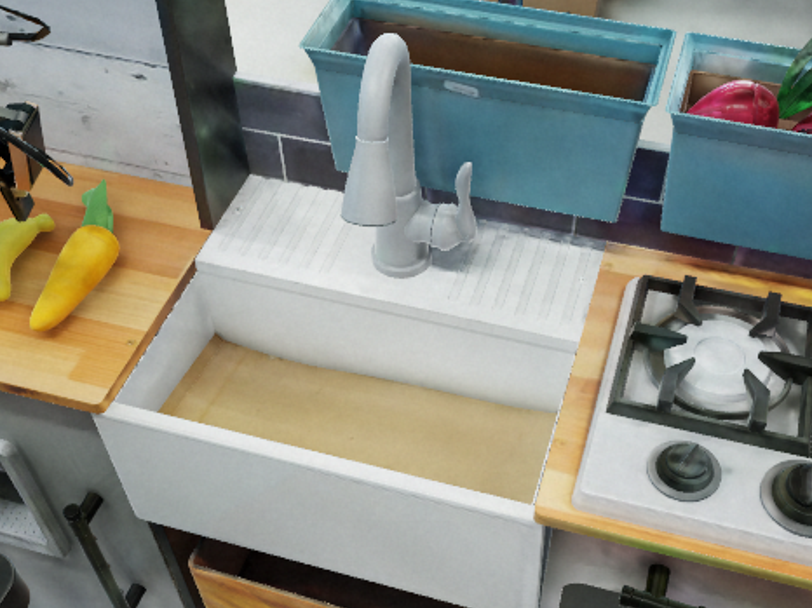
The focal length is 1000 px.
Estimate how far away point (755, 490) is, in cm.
66.4
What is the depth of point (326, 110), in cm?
77.4
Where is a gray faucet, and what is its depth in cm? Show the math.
Position in the image: (373, 192)
Edges: (373, 226), (403, 40)
Apparent span = √((403 − 373)² + (226 − 40)²) = 188 px
Actual span ≈ 12.3 cm
Depth = focal length × actual span ÷ apparent span = 1000 × 12.3 ÷ 188 = 65.4 cm
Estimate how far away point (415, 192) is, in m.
0.765
